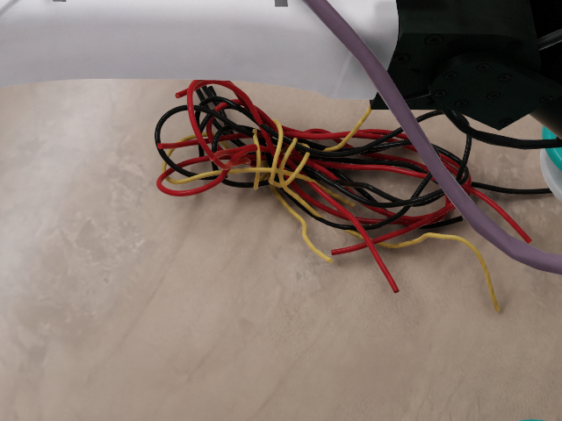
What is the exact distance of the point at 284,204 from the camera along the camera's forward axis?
4.009 ft

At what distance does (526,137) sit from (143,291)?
0.249 meters

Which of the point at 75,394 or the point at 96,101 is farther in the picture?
the point at 96,101

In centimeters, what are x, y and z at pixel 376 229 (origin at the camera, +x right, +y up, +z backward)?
(5.6, -1.1, -121.8)

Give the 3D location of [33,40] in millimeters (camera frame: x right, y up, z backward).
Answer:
(-94, 65, -792)

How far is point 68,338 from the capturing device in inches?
46.73

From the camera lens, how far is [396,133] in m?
1.226

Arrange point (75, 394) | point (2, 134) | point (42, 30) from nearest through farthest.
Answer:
point (42, 30) < point (75, 394) < point (2, 134)

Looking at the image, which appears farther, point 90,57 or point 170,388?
point 170,388

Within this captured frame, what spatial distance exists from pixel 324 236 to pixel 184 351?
109 millimetres

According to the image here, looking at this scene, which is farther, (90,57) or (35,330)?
(35,330)

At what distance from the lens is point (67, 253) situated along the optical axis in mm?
1213

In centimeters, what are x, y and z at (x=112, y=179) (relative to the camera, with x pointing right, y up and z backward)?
(-10.0, 1.9, -123.7)

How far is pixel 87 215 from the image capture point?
1.225 m

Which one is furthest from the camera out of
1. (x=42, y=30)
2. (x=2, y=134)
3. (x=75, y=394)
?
(x=2, y=134)

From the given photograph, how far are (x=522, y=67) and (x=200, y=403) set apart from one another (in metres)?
0.398

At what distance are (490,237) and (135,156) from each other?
46.7cm

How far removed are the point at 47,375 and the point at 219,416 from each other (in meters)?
0.101

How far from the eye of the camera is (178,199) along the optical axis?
1229 millimetres

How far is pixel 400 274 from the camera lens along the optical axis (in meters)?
1.204

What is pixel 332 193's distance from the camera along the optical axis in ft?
4.013

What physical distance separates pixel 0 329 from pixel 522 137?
331 millimetres

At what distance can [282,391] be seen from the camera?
1169 mm
